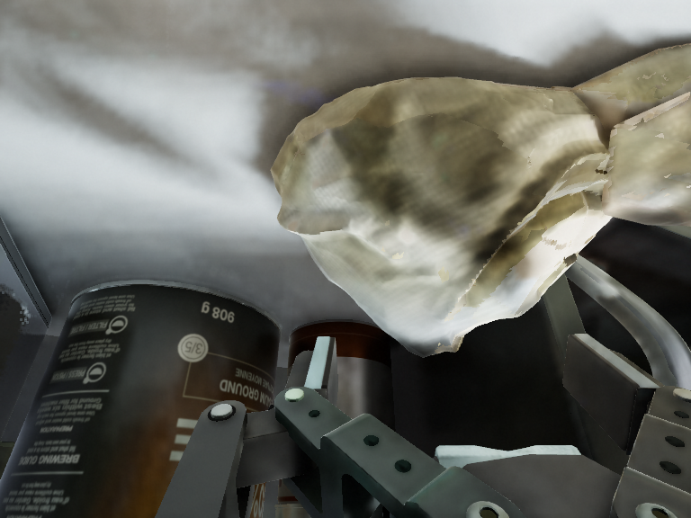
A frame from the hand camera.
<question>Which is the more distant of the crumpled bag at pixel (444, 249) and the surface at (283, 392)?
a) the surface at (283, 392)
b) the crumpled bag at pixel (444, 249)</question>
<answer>b)</answer>
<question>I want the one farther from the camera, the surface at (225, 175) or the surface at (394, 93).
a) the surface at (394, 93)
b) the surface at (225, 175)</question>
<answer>b)</answer>
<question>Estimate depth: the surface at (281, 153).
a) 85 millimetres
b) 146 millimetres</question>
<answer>b)</answer>
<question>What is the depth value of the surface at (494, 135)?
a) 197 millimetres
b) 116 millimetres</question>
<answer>b)</answer>
